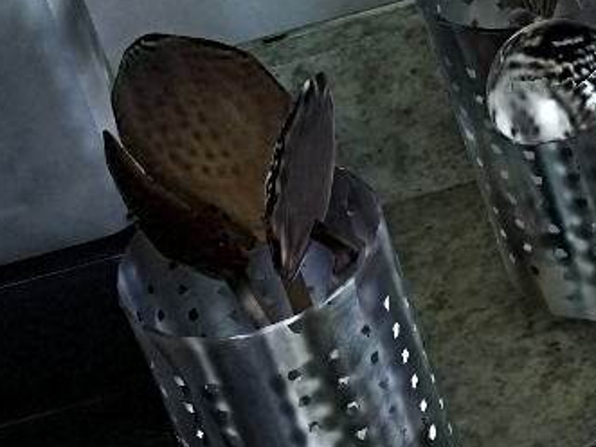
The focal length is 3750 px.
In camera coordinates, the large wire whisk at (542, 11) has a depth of 5.7 feet.
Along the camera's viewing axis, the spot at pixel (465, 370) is 5.9 feet out.
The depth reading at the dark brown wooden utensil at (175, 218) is 5.4 feet.
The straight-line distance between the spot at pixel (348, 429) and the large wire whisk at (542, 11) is 0.8 feet.
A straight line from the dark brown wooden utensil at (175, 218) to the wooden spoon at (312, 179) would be 0.3 feet long.
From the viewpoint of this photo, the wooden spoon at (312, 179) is 5.2 feet away.
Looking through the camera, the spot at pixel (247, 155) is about 5.3 feet away.
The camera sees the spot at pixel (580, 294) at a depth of 5.9 feet.
